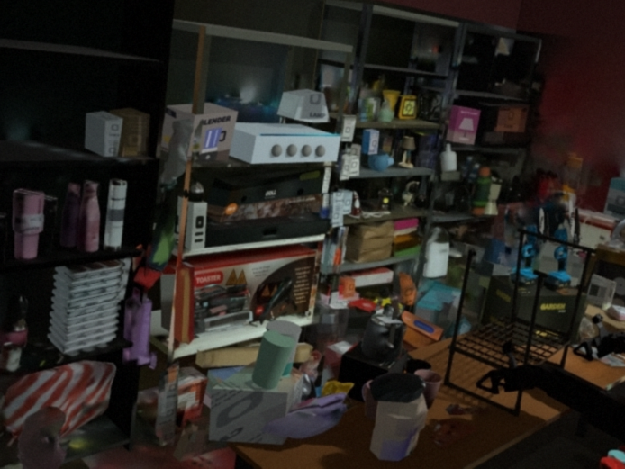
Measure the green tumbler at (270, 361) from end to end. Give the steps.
True size ≈ 14.8 cm
Edges: (262, 387), (280, 334)
Size in pixels = √((280 - 262)² + (387 - 334)²) = 56 px
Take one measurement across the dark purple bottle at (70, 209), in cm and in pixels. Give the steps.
True size ≈ 23.8 cm
Edges: (68, 246), (73, 182)
Size in pixels = √((73 - 68)² + (246 - 182)²) = 64 px
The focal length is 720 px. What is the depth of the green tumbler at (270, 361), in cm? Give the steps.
Distance = focal length · true size / size in pixels = 720 · 14.8 / 56 = 190.3 cm
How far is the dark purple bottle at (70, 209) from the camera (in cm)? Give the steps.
Distance = focal length · true size / size in pixels = 720 · 23.8 / 64 = 267.8 cm
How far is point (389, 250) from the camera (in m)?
3.980
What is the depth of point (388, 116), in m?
3.718
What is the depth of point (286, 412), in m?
1.948
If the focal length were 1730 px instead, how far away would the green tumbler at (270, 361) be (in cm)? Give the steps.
Distance = focal length · true size / size in pixels = 1730 · 14.8 / 56 = 457.2 cm
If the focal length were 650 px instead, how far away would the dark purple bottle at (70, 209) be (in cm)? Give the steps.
Distance = focal length · true size / size in pixels = 650 · 23.8 / 64 = 241.7 cm
